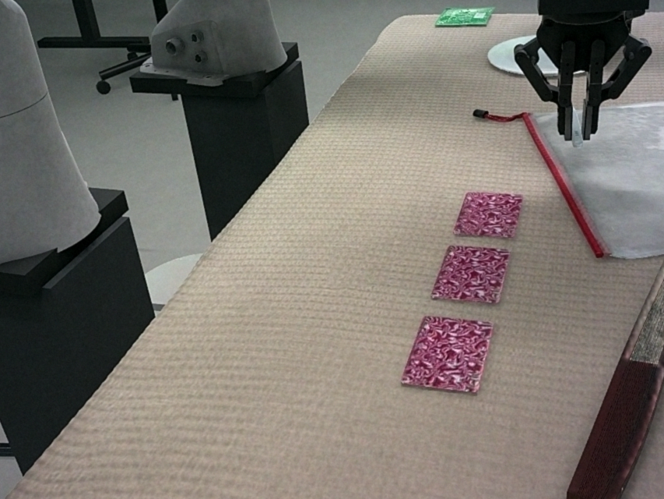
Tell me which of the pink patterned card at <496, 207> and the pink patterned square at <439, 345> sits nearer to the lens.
pink patterned square
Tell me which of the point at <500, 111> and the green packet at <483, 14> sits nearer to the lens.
point at <500, 111>
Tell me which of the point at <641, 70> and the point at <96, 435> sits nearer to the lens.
point at <96, 435>
